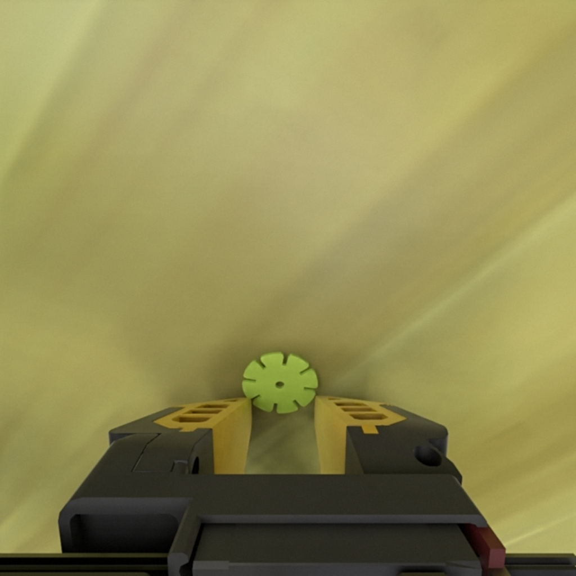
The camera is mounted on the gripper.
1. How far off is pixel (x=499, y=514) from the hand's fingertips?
0.145 meters
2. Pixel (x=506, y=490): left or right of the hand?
right
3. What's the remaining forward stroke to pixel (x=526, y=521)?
0.022 meters
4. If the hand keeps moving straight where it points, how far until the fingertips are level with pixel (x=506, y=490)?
0.015 meters
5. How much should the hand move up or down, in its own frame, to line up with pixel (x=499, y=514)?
0.075 meters down
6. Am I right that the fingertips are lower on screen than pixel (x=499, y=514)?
no
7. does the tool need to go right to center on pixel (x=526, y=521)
yes
